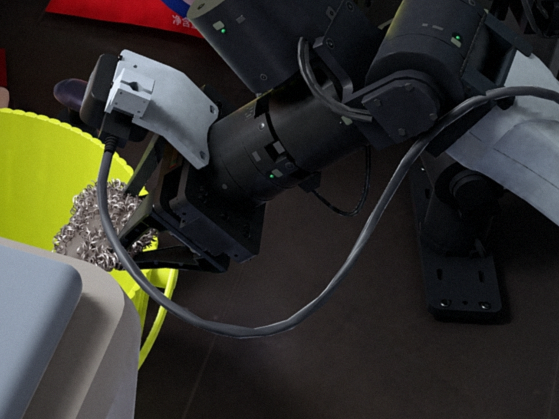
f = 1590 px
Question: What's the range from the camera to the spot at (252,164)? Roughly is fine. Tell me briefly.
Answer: Somewhere near 37 in.

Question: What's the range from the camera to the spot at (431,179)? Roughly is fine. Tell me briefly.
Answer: Somewhere near 57 in.

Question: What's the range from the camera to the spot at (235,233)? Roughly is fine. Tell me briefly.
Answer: Somewhere near 37 in.

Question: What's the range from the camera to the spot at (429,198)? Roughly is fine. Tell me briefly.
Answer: Somewhere near 62 in.

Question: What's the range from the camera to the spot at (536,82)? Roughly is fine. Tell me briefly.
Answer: Somewhere near 35 in.

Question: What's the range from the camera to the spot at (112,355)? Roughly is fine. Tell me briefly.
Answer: Somewhere near 19 in.

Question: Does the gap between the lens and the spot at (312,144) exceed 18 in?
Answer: yep

